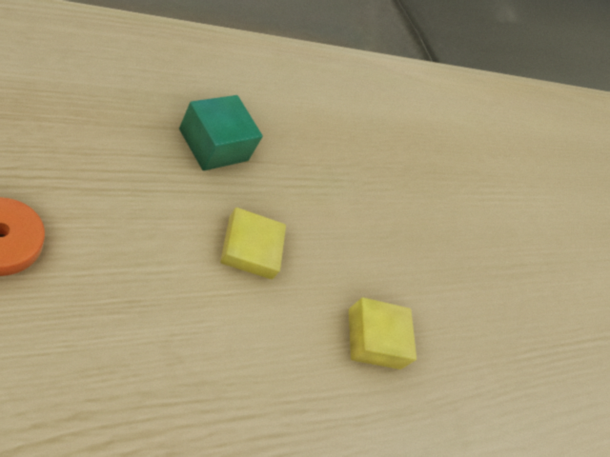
Question: Find which of the green cube @ <225, 135> and pixel <80, 445> lies farther from the camera.
Answer: I think the green cube @ <225, 135>.

Question: Guess how far the yellow block @ <390, 323> is from the lens. Use cm.
Answer: 32.7 cm, roughly.

Question: How far back from the lens is pixel <3, 298>? Use cm.
Answer: 26.2 cm from the camera.

Question: Q: distance between the yellow block @ <390, 323> and pixel <516, 238>? Use cm.
Answer: Approximately 16.4 cm.

